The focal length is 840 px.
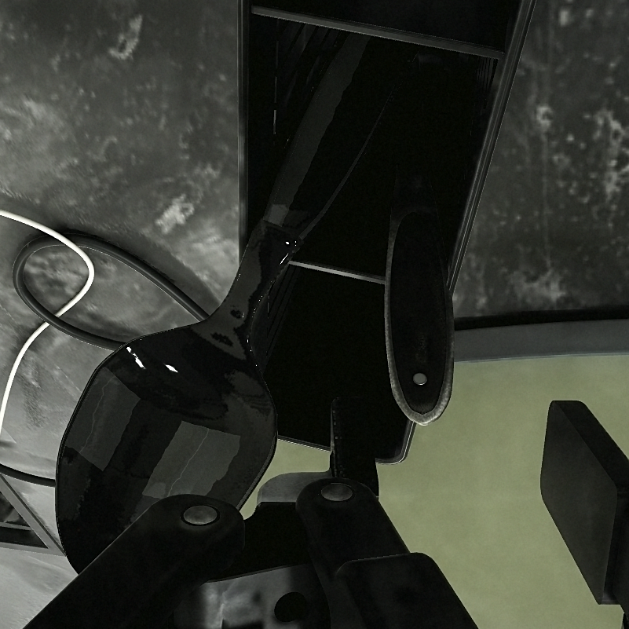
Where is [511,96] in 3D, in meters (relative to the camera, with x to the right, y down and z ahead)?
(0.072, -0.079, 0.303)

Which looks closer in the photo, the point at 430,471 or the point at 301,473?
the point at 301,473

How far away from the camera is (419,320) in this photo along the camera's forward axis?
0.721ft

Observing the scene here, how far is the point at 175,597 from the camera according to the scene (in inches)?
4.06

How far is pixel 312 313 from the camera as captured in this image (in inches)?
13.26

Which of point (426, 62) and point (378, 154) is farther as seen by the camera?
point (426, 62)

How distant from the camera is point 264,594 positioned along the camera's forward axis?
11.6 cm

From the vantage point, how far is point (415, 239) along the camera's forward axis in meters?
0.23

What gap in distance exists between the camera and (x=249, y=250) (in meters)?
0.23

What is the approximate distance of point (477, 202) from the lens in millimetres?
200

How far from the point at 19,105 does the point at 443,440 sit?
0.764 feet

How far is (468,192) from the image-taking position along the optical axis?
0.21 m

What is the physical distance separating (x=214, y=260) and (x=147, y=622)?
31.8 centimetres

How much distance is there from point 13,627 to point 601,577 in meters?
0.94

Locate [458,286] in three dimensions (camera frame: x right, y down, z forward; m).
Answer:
(0.066, -0.013, 0.382)

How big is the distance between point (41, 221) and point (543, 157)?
0.802 ft

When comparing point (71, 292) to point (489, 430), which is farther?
point (71, 292)
